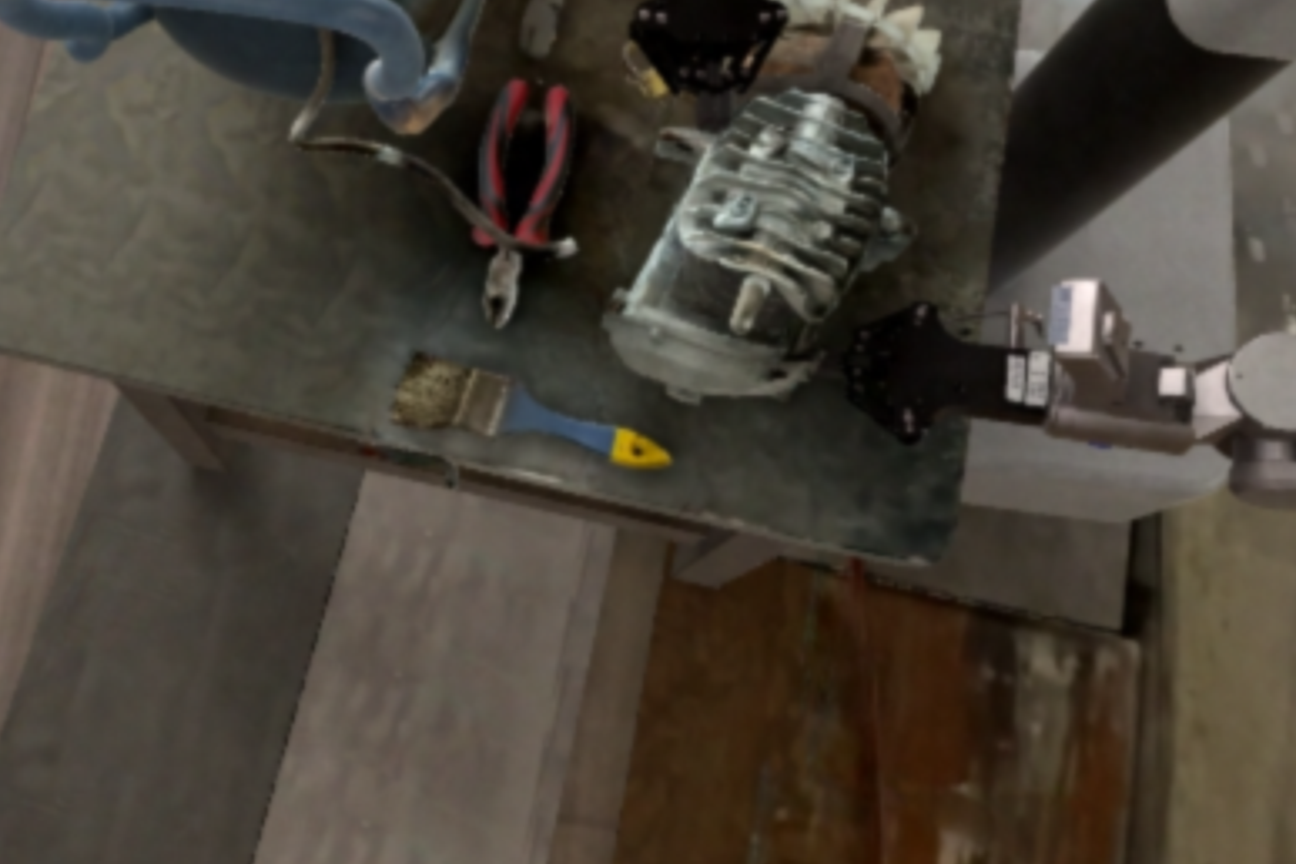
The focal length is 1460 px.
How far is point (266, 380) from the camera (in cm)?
102.9
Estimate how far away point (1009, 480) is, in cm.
150.1
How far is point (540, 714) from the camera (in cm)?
164.5
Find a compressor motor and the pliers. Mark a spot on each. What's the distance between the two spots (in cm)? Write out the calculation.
Compressor motor: pixel (751, 282), depth ~ 79.4 cm
Pliers: pixel (540, 41), depth ~ 110.0 cm
Offset across the image ~ 19.9 cm
Depth offset = 110.0 - 79.4 = 30.6 cm
Total distance = sqrt(offset across the image**2 + depth offset**2) = sqrt(19.9**2 + 30.6**2) = 36.5 cm
